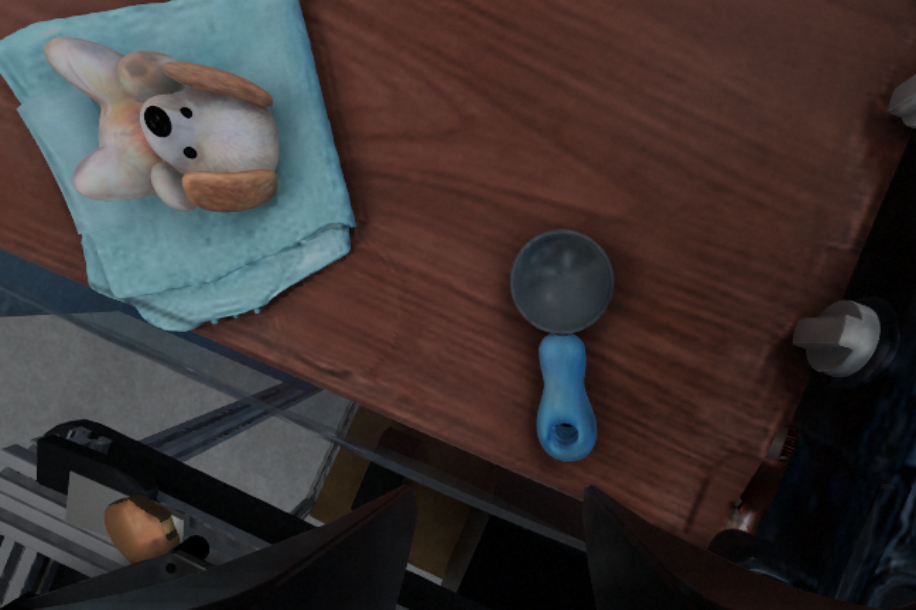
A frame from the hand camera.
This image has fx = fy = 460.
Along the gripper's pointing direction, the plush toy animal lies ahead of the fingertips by eight centimetres.
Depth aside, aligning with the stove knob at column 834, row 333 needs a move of eleven centimetres right and two centimetres up.
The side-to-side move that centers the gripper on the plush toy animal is eleven centimetres left.
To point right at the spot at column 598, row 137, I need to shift four centimetres right and seven centimetres up.
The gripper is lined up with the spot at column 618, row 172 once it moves four centimetres right and six centimetres up.
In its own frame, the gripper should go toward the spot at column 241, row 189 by nine centimetres left and six centimetres up.
